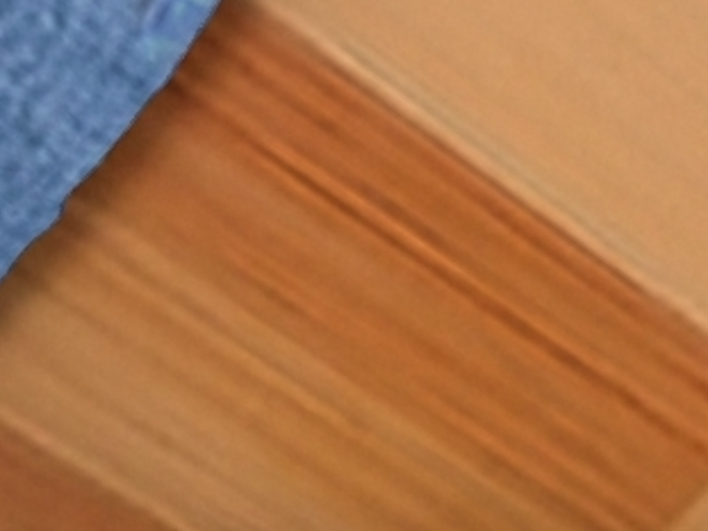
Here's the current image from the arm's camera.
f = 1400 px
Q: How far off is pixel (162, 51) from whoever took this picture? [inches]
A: 5.7 inches.
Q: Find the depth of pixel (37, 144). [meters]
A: 0.152 meters.
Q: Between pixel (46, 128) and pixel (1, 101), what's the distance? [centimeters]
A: 0.5 centimeters.
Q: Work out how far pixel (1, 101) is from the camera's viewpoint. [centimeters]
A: 15.0 centimeters.
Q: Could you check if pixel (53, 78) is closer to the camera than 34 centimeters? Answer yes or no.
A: Yes.
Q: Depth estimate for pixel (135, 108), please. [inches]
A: 5.8 inches.
